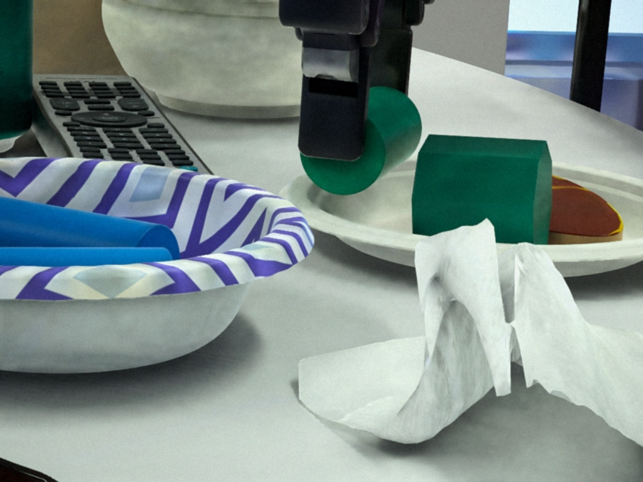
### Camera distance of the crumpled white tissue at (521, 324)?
20.6 inches

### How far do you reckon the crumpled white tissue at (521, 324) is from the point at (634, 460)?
2.0 inches

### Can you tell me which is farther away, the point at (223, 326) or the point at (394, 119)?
the point at (394, 119)

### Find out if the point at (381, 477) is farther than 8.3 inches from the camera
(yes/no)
yes

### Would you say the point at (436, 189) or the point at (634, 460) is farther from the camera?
the point at (436, 189)

